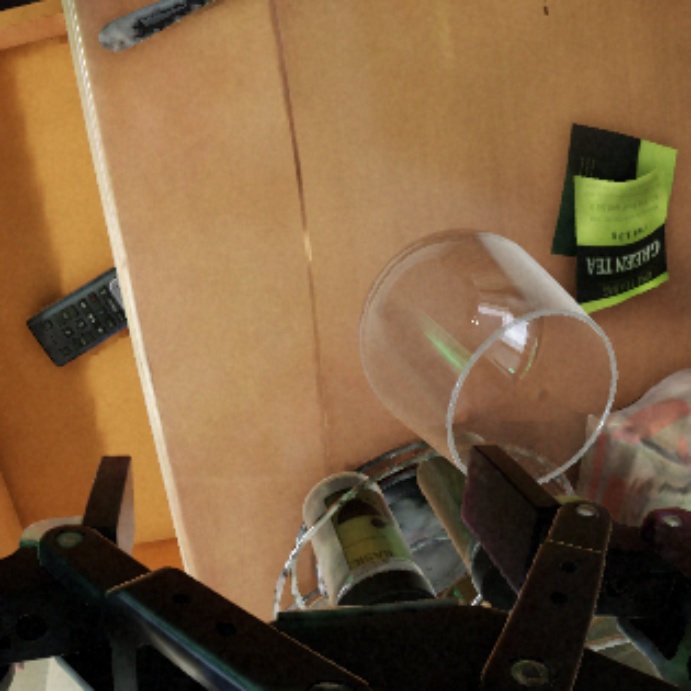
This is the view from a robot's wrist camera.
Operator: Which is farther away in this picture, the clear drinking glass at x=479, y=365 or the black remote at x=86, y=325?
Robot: the black remote
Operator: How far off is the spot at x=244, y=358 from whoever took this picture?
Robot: about 30.9 centimetres
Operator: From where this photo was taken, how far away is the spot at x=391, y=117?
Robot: about 28.5 centimetres
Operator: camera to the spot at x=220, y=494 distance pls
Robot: about 33.5 centimetres
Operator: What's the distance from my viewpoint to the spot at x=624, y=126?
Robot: about 31.8 centimetres
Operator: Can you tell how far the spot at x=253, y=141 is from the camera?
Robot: about 27.2 centimetres
